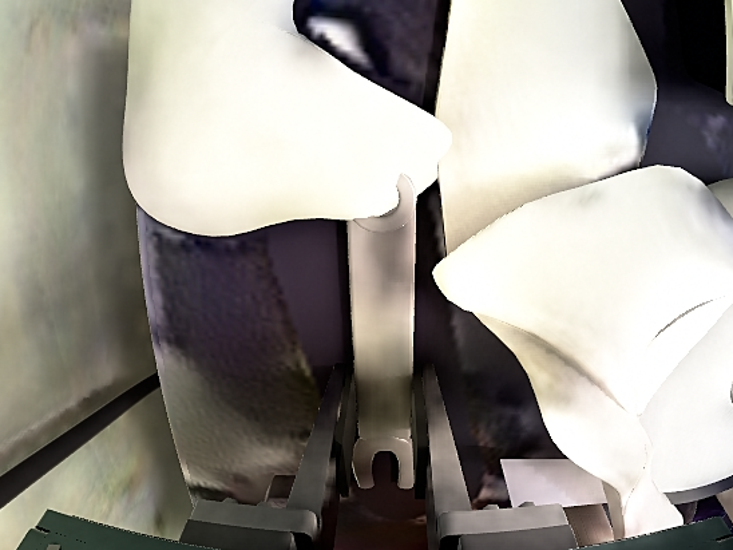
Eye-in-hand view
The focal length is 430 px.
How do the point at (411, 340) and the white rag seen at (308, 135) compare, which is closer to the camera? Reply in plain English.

The white rag seen at (308, 135), by the look of it.

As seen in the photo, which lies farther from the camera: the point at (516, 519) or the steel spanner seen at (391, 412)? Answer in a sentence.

That's the steel spanner seen at (391, 412).

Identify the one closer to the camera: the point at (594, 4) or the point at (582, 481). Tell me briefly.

the point at (594, 4)

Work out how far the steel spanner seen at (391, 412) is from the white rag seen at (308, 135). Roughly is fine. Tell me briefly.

Straight line: 10 cm.

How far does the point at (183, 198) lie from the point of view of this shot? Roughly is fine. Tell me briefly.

Close to 12 cm.

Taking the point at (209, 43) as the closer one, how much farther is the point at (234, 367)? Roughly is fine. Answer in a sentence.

It's 5 cm deeper.

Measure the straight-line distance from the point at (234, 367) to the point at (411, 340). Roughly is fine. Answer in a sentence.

I get 7 cm.

